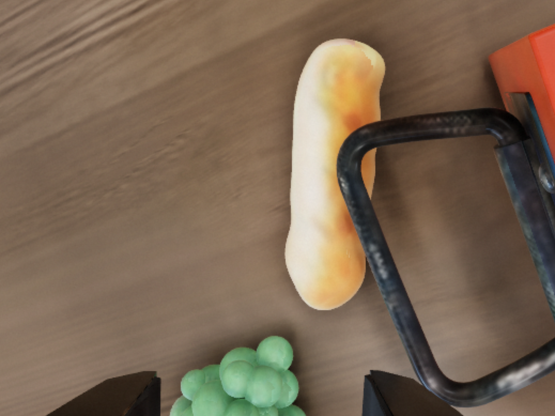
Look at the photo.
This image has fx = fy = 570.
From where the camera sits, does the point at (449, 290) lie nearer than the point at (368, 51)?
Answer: no
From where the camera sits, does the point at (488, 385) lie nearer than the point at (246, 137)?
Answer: yes
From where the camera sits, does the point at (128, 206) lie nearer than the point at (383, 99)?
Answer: no
